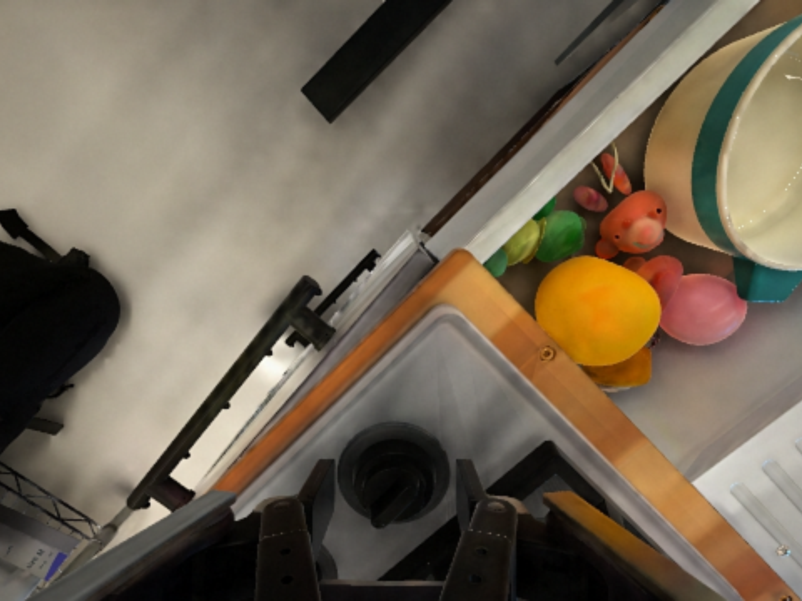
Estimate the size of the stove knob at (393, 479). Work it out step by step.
Real size: about 3.5 cm
Endpoints: (357, 498), (432, 460)
Size in the image = sqrt((432 - 357)^2 + (498 - 460)^2) = 84 px
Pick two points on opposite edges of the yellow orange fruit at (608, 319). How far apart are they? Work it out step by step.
Real size: about 6.0 cm
Endpoints: (556, 267), (639, 350)
Size in the image = sqrt((639 - 556)^2 + (350 - 267)^2) = 117 px
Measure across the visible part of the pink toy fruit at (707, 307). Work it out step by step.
Real size: about 4.3 cm
Endpoints: (688, 343), (723, 279)
Size in the image = sqrt((723 - 688)^2 + (343 - 279)^2) = 73 px
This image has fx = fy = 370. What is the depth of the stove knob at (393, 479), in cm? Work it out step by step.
Depth = focal length * real size / size in the image = 370 * 3.5 / 84 = 15.4 cm
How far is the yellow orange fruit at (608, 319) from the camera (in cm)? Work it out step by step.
Depth = focal length * real size / size in the image = 370 * 6.0 / 117 = 19.0 cm
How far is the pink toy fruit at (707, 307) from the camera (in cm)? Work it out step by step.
Depth = focal length * real size / size in the image = 370 * 4.3 / 73 = 21.8 cm
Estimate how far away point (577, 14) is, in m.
0.638
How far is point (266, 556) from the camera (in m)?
0.081
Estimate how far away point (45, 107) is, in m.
0.662
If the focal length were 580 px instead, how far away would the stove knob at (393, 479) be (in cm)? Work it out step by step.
Depth = focal length * real size / size in the image = 580 * 3.5 / 84 = 24.2 cm
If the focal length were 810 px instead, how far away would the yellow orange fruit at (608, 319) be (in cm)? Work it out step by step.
Depth = focal length * real size / size in the image = 810 * 6.0 / 117 = 41.5 cm
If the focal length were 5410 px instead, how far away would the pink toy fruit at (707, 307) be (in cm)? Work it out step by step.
Depth = focal length * real size / size in the image = 5410 * 4.3 / 73 = 318.7 cm
